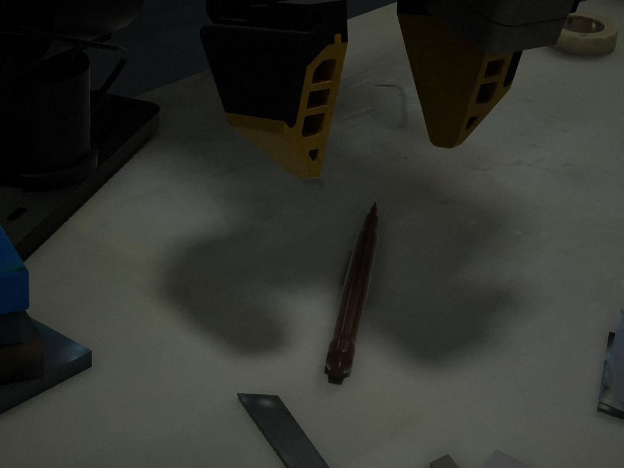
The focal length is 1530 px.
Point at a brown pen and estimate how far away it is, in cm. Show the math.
Position in the image: (351, 307)
Edges: (343, 286), (367, 292)
Span in pixels = sqrt((367 - 343)**2 + (292 - 286)**2) = 25 px
Physical span ~ 1.2 cm
Distance = focal length * physical span / span in pixels = 1530 * 1.2 / 25 = 73.4 cm
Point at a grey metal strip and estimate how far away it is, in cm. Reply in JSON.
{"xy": [265, 415], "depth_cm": 64.7}
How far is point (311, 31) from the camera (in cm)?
56.8
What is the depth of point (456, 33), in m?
0.66
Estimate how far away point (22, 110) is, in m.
0.77
